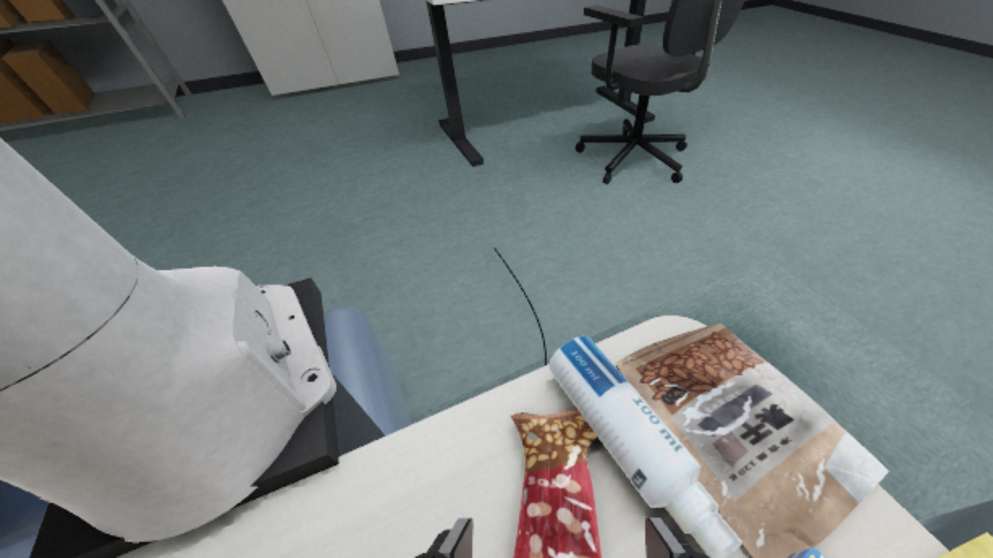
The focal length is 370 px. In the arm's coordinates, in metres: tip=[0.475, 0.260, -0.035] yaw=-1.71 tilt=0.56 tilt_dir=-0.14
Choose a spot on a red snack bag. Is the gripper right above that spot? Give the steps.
Red snack bag: pixel (555, 516)
Spot straight below the gripper: (557, 550)
Offset right in the picture: about -0.001 m
Offset up in the picture: about 0.018 m
Picture right, in the arm's axes = (cos(yaw), sin(yaw)) = (cos(-1.71), sin(-1.71)) = (-0.139, -0.990)
Picture up, in the arm's axes = (-sin(yaw), cos(yaw)) = (0.990, -0.139)
Move = offset right * picture right + offset up * picture up = -0.001 * (-0.139, -0.990) + 0.018 * (0.990, -0.139) = (0.018, -0.002) m
New position = tip + move = (0.475, 0.260) + (0.018, -0.002) = (0.493, 0.258) m
Distance to move = sqrt(0.018^2 + (-0.002)^2) = 0.018 m
Lined up (within 0.02 m)? 0.018 < 0.02, so yes
